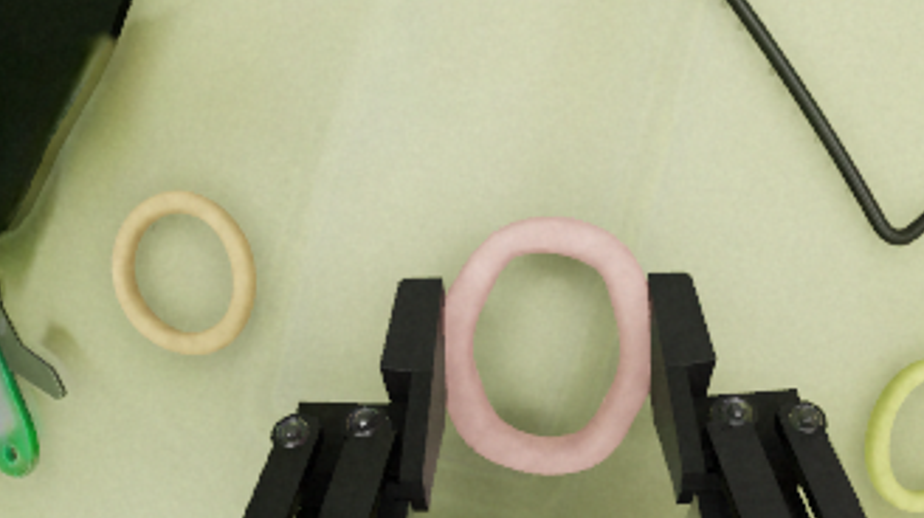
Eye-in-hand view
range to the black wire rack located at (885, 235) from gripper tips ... 9.1 cm
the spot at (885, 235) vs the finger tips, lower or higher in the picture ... higher
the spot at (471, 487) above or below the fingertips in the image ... below
